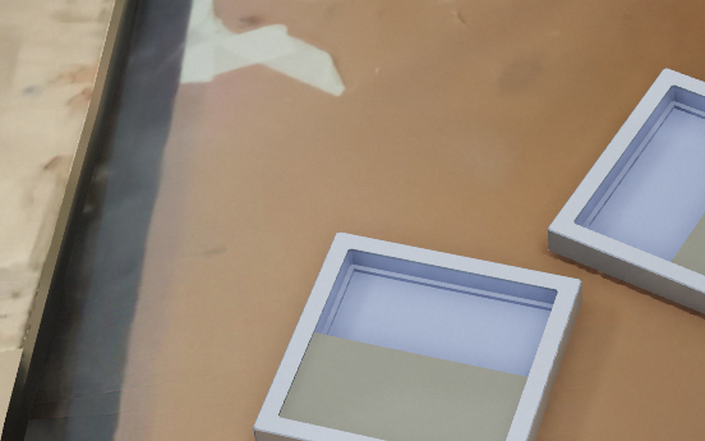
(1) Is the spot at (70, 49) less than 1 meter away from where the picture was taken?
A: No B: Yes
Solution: A
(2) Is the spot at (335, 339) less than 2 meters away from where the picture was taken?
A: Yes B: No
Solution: A
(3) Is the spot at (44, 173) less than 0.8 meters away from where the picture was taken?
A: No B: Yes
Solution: A
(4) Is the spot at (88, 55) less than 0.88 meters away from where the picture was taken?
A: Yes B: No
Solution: B
